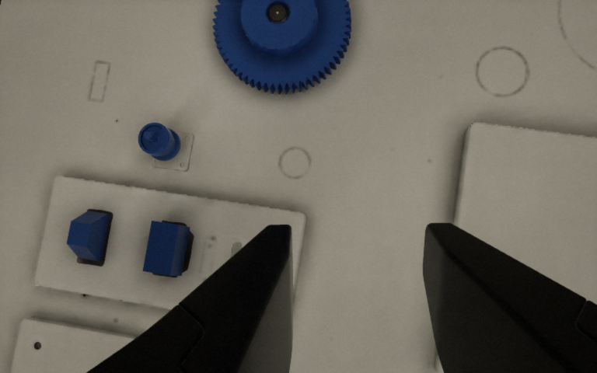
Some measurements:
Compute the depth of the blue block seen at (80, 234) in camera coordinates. 26.7 cm.
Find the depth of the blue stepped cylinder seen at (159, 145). 26.8 cm.
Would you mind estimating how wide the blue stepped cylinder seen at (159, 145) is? 1.4 cm.
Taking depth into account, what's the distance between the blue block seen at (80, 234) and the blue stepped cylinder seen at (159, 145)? 5.0 cm.
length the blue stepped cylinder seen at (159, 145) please 1.9 cm.
